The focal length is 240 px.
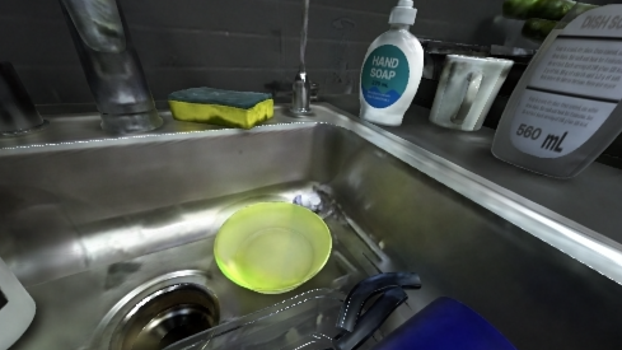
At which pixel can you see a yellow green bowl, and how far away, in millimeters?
(285,239), 298 millimeters

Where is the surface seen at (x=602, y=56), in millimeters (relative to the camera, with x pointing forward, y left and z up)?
(188, -224, 89)

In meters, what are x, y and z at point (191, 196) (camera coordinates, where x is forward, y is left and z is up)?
(0.305, 0.150, -0.030)

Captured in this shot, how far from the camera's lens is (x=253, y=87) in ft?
1.446

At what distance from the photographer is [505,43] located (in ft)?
2.297

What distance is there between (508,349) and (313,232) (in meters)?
0.221

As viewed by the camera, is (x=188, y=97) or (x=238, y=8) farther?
(x=238, y=8)

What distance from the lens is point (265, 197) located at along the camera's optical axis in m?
0.354

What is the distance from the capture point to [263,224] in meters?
0.306

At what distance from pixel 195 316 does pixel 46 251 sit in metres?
0.169

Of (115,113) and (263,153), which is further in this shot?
(263,153)

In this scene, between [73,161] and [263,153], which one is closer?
[73,161]

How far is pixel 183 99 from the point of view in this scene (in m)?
0.285

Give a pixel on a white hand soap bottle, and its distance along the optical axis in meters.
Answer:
[397,71], 0.299 meters

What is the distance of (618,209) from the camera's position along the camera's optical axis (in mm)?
186

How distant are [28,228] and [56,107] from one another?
0.164 meters

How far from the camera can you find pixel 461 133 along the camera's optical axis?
0.339 meters

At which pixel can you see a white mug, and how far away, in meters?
(466, 83), 0.315 meters

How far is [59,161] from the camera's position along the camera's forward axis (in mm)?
231

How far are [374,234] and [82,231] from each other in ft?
1.096
